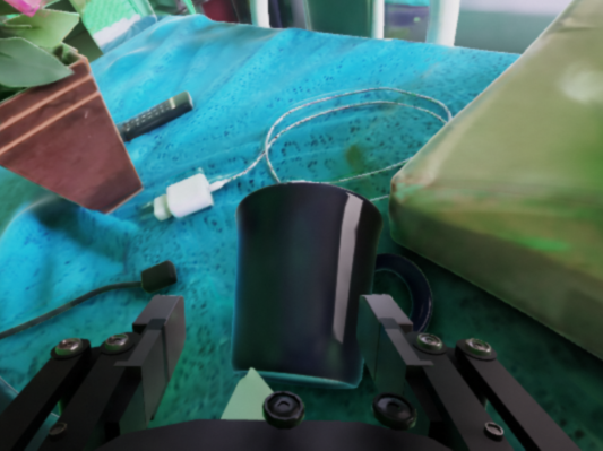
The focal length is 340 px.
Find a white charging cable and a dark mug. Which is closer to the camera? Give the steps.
White charging cable: pixel (218, 183), depth: about 35.0 cm
Dark mug: pixel (332, 227), depth: about 18.4 cm
Depths: 18.4 < 35.0
Answer: dark mug
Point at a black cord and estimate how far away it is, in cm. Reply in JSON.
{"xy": [166, 268], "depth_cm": 29.8}
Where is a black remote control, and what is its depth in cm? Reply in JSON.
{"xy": [129, 128], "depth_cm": 48.9}
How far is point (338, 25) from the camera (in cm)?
53.7
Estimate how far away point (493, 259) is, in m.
0.19
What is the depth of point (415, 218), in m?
0.21
